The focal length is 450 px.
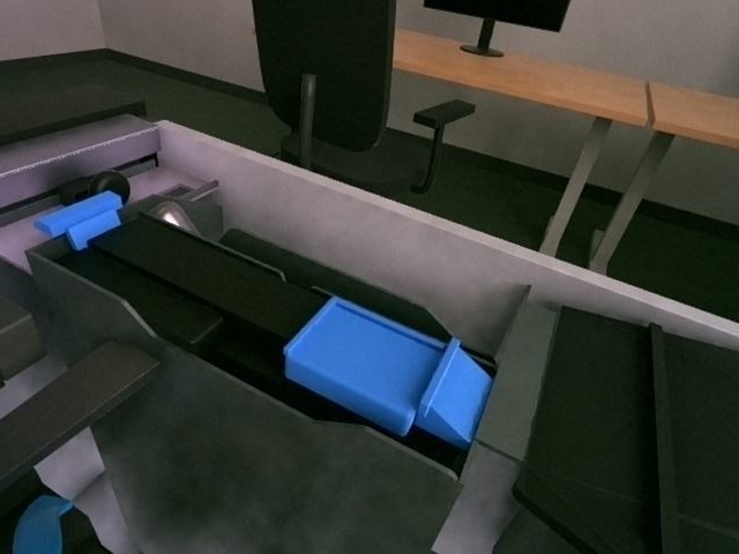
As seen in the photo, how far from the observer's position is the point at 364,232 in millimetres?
137

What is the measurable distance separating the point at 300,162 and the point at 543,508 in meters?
1.36

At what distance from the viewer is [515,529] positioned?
6.24 inches

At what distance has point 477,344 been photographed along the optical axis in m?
0.14

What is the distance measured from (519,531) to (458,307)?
0.266 feet

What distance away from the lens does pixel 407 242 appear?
0.435 ft

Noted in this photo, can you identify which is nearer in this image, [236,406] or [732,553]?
[732,553]

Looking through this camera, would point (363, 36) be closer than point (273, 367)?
No

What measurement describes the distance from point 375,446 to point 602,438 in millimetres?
42

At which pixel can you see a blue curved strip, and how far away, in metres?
(46, 513), 0.092 metres

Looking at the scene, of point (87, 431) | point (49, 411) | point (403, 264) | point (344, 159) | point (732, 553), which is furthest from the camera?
point (344, 159)

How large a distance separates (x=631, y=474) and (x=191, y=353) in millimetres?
85

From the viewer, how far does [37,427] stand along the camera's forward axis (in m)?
0.09

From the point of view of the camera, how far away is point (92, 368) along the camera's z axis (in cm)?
9.8

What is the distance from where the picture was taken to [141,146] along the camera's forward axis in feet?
0.49

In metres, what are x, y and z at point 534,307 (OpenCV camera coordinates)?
(0.041, 0.008, 0.113)

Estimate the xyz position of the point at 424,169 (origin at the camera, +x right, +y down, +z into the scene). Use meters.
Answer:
(0.183, -0.361, 1.522)

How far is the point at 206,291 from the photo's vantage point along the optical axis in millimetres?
101
